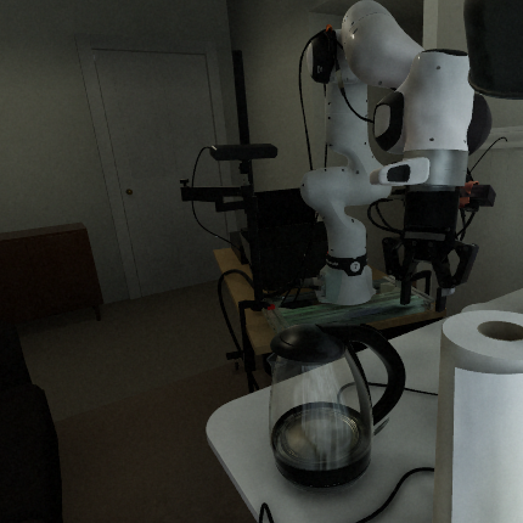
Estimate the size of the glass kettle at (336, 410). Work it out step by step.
Real size: about 21.5 cm
Opposite edges: (335, 323), (338, 483)
Size in the image = sqrt((338 - 335)^2 + (483 - 323)^2) = 160 px
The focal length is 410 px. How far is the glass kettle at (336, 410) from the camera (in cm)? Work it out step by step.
Distance from the camera = focal length * real size / size in the image = 410 * 21.5 / 160 = 55.1 cm
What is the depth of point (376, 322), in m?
1.200
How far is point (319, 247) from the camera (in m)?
1.497
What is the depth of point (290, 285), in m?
1.276
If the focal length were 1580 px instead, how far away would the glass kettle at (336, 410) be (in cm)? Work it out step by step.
Distance from the camera = focal length * real size / size in the image = 1580 * 21.5 / 160 = 212.3 cm
